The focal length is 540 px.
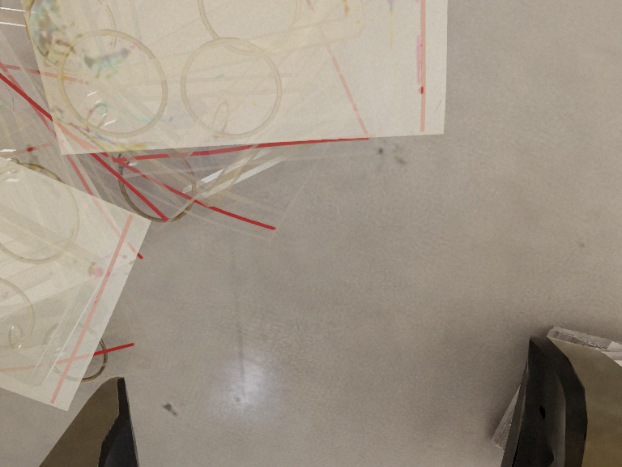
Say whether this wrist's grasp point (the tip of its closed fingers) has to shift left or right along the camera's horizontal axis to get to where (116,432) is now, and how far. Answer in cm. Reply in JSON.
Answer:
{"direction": "left", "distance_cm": 3.8}

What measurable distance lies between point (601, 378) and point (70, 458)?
0.09 m

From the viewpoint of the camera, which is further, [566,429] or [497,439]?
[497,439]

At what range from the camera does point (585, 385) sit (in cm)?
8.3

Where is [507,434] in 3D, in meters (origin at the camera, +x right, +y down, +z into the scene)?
(0.074, 0.076, 0.203)

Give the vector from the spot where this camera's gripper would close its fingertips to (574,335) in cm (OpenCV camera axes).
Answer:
(9.2, 0.0, 6.2)

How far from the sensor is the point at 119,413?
104mm

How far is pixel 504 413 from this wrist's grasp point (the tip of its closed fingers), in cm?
11.0

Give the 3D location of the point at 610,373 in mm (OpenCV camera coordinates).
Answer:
(48, 22, 86)

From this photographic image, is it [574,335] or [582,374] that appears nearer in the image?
[582,374]

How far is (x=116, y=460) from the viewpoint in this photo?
3.93 inches

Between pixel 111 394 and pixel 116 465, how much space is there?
0.01 m

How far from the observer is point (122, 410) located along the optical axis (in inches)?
4.13

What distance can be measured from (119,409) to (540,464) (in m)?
0.08

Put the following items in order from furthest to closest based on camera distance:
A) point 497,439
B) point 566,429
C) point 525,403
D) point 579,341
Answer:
point 497,439
point 579,341
point 525,403
point 566,429

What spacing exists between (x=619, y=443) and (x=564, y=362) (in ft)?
0.05

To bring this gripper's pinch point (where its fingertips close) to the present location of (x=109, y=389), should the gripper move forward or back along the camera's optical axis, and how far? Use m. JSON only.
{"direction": "back", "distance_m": 0.019}

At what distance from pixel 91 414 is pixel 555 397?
8.4 centimetres

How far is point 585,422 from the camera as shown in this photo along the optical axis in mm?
79

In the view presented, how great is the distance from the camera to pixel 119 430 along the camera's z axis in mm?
100

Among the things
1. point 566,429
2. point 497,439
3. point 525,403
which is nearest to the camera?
point 566,429

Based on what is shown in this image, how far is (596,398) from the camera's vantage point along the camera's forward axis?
0.08 m

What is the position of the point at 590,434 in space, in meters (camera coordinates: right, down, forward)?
(0.040, 0.029, 0.077)

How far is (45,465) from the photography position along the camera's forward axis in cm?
9.3

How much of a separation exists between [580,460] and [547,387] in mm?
15

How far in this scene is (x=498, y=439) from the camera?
207 mm

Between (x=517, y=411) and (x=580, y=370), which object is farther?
(x=517, y=411)
